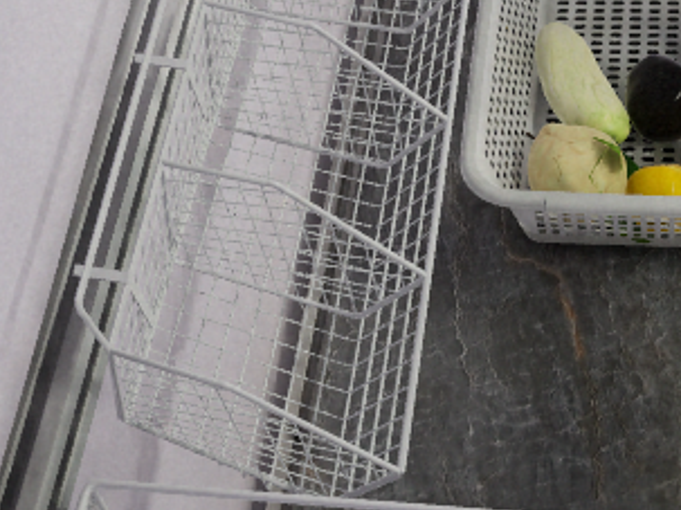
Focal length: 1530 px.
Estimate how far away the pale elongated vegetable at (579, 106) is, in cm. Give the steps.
Physical size ≈ 4.9 cm
Endpoints: (558, 119), (610, 87)
Size in the image = √((610 − 558)² + (119 − 87)²) = 61 px
Distance = focal length × physical size ÷ size in the image = 1530 × 4.9 ÷ 61 = 122.9 cm
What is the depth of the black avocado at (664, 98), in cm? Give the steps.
Physical size ≈ 7.1 cm
Endpoints: (664, 56), (664, 143)
Size in the image = 143 − 56 = 87 px
Distance = focal length × physical size ÷ size in the image = 1530 × 7.1 ÷ 87 = 124.9 cm
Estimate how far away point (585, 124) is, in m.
1.203
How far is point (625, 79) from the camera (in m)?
1.272
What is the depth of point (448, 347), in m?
1.146
